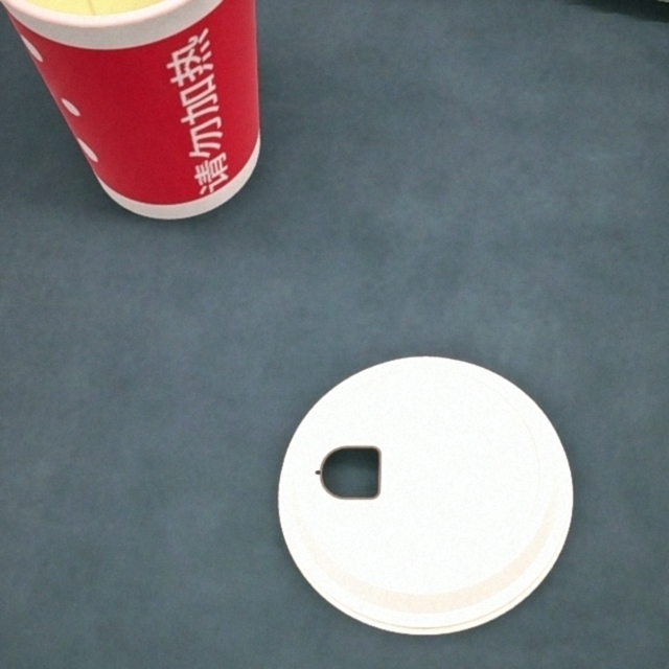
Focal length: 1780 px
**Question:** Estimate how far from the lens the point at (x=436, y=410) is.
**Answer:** 48.1 cm.

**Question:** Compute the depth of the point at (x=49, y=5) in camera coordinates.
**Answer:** 50.1 cm.

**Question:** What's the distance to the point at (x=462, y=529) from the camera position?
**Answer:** 46.5 cm.

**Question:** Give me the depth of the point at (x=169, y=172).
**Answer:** 50.5 cm.

